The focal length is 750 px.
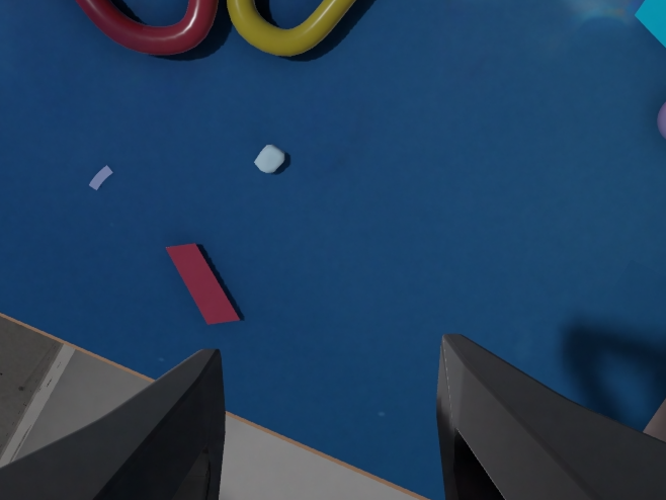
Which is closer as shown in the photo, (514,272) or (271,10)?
(271,10)

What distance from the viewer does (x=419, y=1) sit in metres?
0.230

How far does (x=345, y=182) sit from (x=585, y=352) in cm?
10.4

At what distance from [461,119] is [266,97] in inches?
2.46

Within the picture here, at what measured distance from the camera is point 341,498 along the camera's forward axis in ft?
3.736

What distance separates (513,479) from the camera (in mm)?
70

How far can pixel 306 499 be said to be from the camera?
1.138m

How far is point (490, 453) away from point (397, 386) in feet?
0.628

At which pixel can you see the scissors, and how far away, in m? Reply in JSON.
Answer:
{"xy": [146, 36], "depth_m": 0.223}

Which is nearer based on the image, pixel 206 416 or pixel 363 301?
pixel 206 416

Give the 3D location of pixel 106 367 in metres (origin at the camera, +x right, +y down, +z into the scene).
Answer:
(-0.322, 0.168, 1.071)

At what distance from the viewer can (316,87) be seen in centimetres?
23.7

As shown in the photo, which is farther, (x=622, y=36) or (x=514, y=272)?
(x=514, y=272)

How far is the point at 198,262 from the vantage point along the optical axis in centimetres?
25.0

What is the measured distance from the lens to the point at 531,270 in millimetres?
256

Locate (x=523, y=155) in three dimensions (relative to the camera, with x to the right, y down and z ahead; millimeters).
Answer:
(62, -31, 245)

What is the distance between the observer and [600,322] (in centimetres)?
26.2

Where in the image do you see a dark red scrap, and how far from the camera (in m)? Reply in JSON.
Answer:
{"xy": [223, 311], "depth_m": 0.256}

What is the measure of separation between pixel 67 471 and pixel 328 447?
0.220 meters
